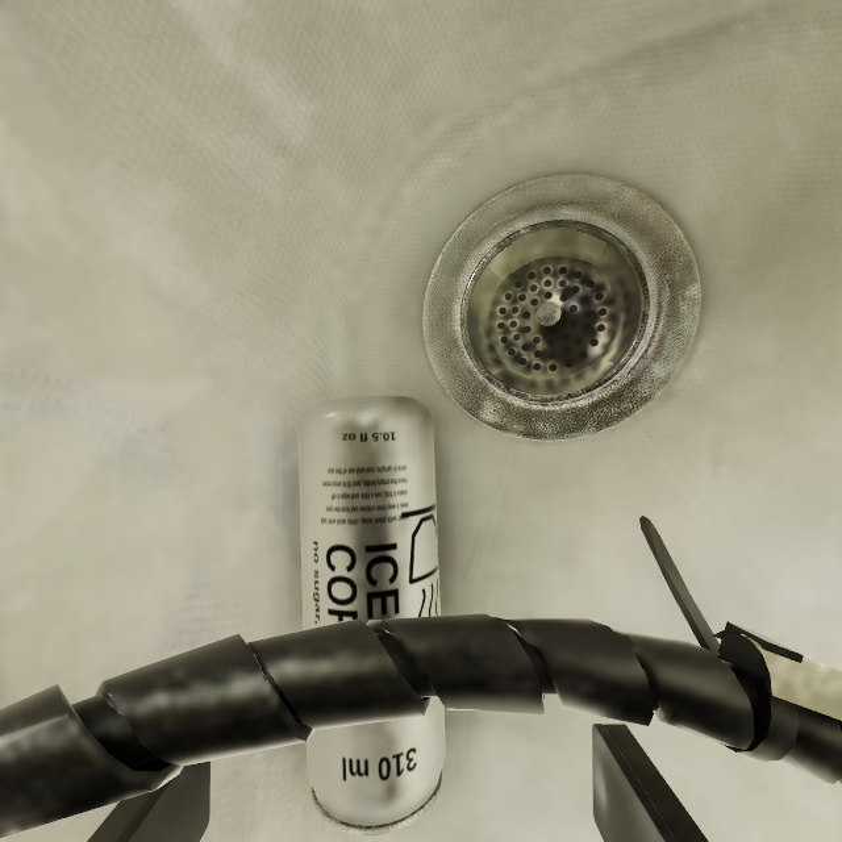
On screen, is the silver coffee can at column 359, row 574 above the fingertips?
Yes
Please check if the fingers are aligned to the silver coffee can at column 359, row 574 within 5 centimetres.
Yes
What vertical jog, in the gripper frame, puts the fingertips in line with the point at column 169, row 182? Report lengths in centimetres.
15.5 centimetres up
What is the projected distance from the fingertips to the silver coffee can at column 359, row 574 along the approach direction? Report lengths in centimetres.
4.4 centimetres
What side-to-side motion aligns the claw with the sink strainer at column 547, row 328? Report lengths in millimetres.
65 millimetres right
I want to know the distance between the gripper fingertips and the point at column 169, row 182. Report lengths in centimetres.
17.3 centimetres
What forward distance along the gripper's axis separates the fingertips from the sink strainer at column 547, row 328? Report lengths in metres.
0.094 metres
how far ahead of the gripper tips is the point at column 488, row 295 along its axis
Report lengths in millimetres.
97 millimetres
